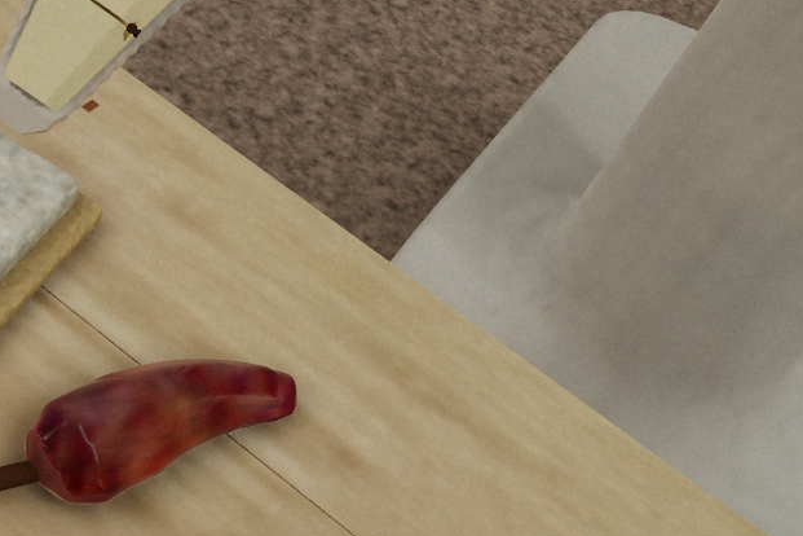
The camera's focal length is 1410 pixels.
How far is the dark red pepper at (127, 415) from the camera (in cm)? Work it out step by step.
Physical size ≈ 4.7 cm
Opposite edges: (108, 373), (156, 475)
Size in pixels = √((156 − 108)² + (475 − 373)²) = 113 px
Distance from the camera = focal length × physical size / size in pixels = 1410 × 4.7 / 113 = 58.6 cm
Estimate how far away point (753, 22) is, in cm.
80.3
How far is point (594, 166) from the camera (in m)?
1.11
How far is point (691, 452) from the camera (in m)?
0.94
